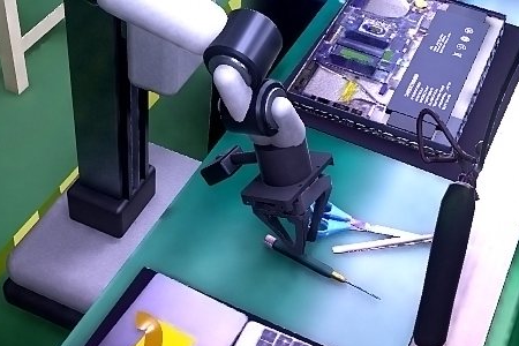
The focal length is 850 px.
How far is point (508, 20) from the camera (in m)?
1.385
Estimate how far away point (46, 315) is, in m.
1.758
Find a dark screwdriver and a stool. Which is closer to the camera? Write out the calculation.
Dark screwdriver: at (331, 272), depth ~ 98.3 cm
Stool: at (14, 50), depth ~ 227.5 cm
Comparison: 98.3 < 227.5
Answer: dark screwdriver
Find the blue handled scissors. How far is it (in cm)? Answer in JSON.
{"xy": [347, 224], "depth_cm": 104.1}
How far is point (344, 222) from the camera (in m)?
1.044
